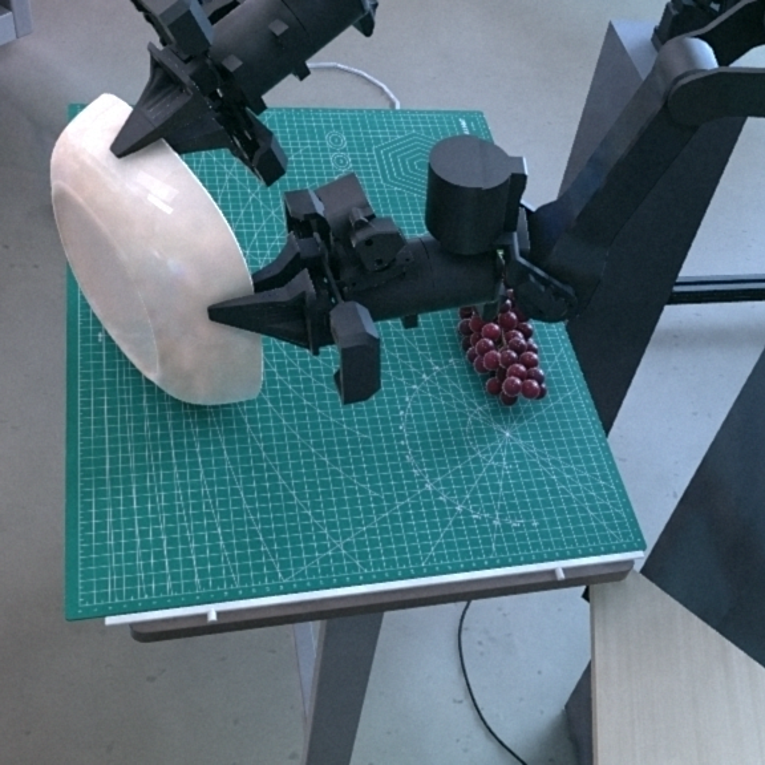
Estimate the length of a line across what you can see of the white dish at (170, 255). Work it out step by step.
Physical span ≈ 23.7 cm
Edge pixels: (67, 126), (249, 399)
Span in pixels = √((249 − 67)² + (399 − 126)²) = 328 px
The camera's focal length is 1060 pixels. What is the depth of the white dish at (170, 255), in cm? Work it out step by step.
Depth = focal length × physical span ÷ span in pixels = 1060 × 23.7 ÷ 328 = 76.6 cm
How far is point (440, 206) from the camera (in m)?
0.723
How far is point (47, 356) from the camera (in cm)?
179.4
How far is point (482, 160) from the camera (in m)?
0.725
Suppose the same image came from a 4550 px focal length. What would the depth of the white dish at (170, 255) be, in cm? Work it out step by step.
Depth = focal length × physical span ÷ span in pixels = 4550 × 23.7 ÷ 328 = 328.8 cm
